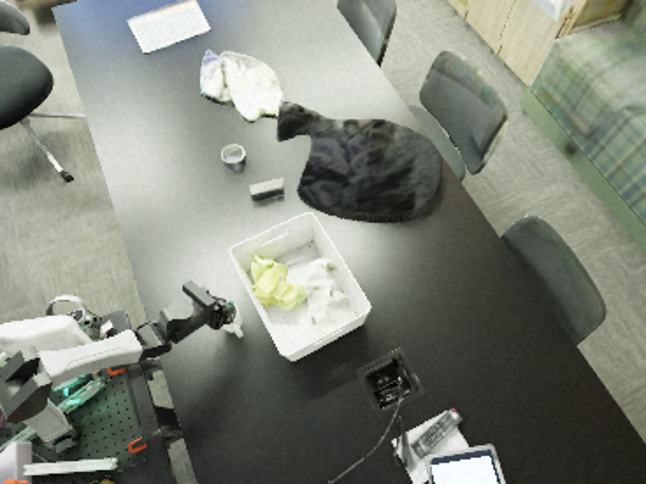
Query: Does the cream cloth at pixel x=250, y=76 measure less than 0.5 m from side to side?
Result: Yes.
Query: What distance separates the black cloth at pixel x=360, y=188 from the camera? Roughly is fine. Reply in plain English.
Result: Looks like 1.4 m.
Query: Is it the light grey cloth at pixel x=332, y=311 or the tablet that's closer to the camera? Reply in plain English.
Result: The tablet, it seems.
